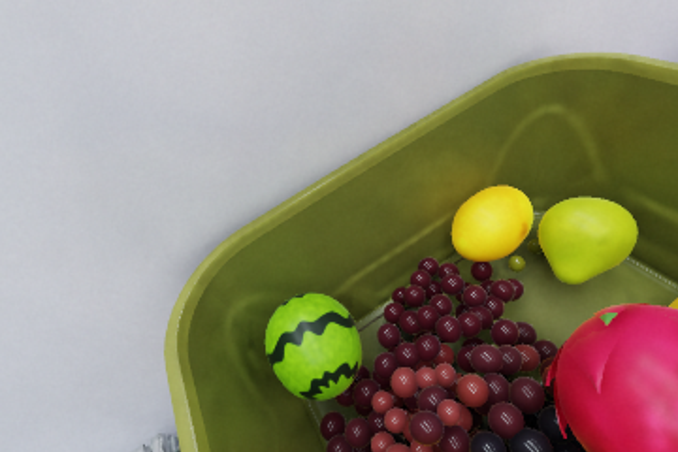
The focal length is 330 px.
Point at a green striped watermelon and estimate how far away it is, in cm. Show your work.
Position in the image: (315, 347)
Edges: (276, 308), (352, 384)
Size in the image = √((352 − 276)² + (384 − 308)²) = 107 px
True size ≈ 7.8 cm
Depth = focal length × true size ÷ size in the image = 330 × 7.8 ÷ 107 = 24.1 cm
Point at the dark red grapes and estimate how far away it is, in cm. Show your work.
Position in the image: (471, 298)
Edges: (384, 308), (512, 320)
Size in the image = √((512 − 384)² + (320 − 308)²) = 129 px
True size ≈ 11.0 cm
Depth = focal length × true size ÷ size in the image = 330 × 11.0 ÷ 129 = 28.1 cm
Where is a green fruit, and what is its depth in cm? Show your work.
Position in the image: (575, 243)
Edges: (570, 197), (605, 270)
Size in the image = √((605 − 570)² + (270 − 197)²) = 81 px
True size ≈ 6.6 cm
Depth = focal length × true size ÷ size in the image = 330 × 6.6 ÷ 81 = 26.9 cm
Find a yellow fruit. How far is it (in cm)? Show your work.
Position in the image: (486, 226)
Edges: (461, 254), (523, 192)
Size in the image = √((523 − 461)² + (254 − 192)²) = 88 px
True size ≈ 8.0 cm
Depth = focal length × true size ÷ size in the image = 330 × 8.0 ÷ 88 = 30.0 cm
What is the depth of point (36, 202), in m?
0.175
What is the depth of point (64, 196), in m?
0.180
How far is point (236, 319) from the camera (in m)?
0.254
